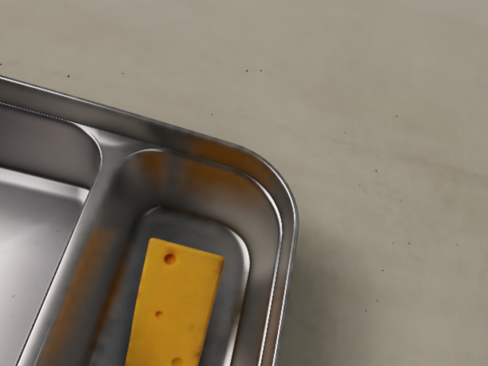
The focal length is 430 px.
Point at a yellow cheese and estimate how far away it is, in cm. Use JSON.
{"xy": [179, 345], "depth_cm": 20.3}
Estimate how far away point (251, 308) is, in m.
0.213
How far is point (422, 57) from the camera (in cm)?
36.3
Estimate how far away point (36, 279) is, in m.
0.213
